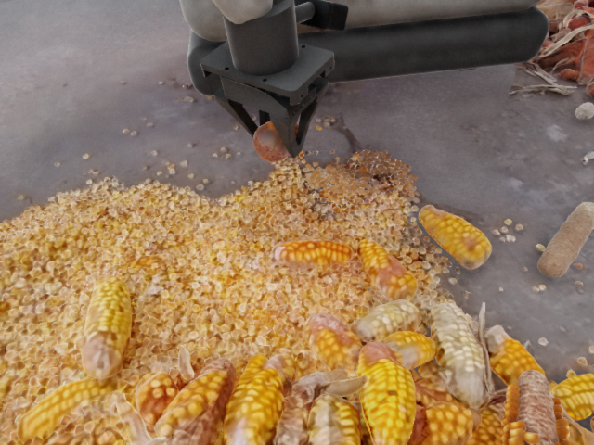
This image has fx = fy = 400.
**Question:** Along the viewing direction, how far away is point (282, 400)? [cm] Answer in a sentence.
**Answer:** Relative to the camera, point (282, 400) sits at a depth of 27cm.

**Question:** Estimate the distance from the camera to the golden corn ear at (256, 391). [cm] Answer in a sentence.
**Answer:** The golden corn ear at (256, 391) is at a depth of 26cm.

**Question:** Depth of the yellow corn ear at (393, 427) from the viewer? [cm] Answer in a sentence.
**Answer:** By my estimate, the yellow corn ear at (393, 427) is 23cm from the camera.

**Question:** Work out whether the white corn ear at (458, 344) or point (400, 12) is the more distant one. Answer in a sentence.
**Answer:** Checking the white corn ear at (458, 344) against point (400, 12), the farther from the camera turns out to be point (400, 12).

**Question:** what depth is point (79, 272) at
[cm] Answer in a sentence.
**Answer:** The camera sees point (79, 272) at a depth of 39cm.

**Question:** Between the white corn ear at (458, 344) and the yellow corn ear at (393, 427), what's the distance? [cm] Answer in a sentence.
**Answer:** Going straight from the white corn ear at (458, 344) to the yellow corn ear at (393, 427) covers 11cm.

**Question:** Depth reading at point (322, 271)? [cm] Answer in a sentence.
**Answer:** Measured from the camera, point (322, 271) is 40cm away.

